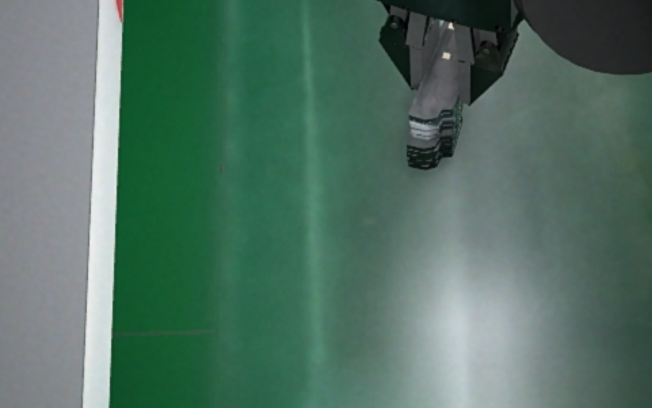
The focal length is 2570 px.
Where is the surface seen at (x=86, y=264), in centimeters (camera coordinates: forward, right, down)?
(78.9, -7.4, 1.9)

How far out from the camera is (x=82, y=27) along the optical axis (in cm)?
83.4

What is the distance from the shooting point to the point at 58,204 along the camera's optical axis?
2.627 ft

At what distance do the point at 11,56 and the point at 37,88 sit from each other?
16 mm

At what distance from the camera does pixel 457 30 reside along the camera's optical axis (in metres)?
1.231

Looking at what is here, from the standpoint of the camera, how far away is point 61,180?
0.805 m

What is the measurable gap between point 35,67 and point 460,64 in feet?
1.500

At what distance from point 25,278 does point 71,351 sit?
3.0 cm

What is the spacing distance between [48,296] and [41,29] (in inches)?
3.90

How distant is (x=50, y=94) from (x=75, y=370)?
0.100m

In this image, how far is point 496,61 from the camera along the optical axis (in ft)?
4.077

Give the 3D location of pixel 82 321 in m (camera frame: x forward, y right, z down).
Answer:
(0.779, -0.074, 0.036)

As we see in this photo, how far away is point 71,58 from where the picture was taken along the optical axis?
2.717 feet

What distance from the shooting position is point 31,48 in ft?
2.727

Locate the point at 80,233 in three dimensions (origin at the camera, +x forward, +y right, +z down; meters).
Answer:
(0.795, -0.076, 0.009)

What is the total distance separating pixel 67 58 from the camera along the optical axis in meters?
0.828

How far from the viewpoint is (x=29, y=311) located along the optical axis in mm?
782
